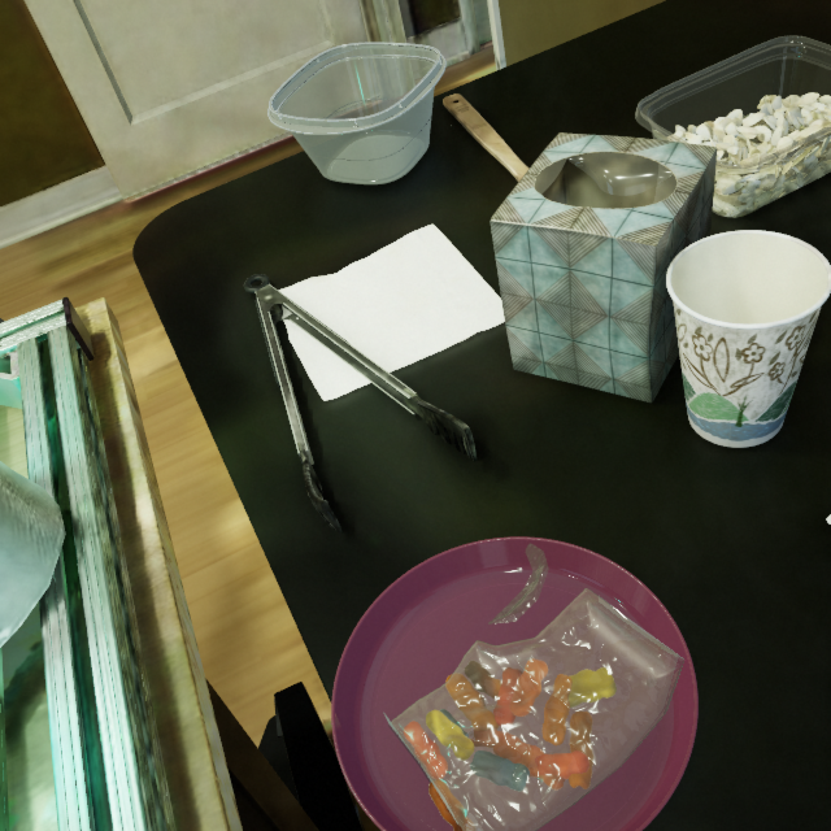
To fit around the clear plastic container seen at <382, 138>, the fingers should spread 0.161m.
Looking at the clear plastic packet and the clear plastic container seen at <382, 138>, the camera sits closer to the clear plastic packet.
